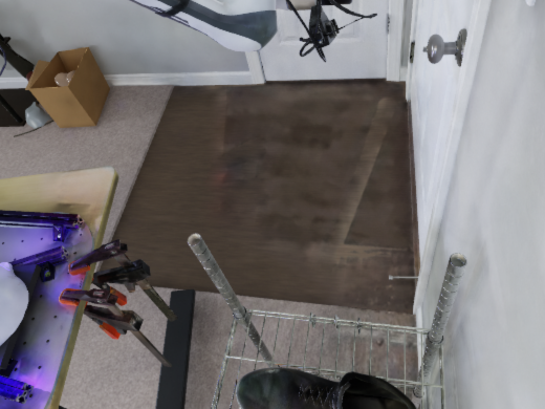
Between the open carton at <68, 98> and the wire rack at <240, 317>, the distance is 1.67 m.
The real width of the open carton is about 0.34 m.
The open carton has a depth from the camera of 2.11 m.
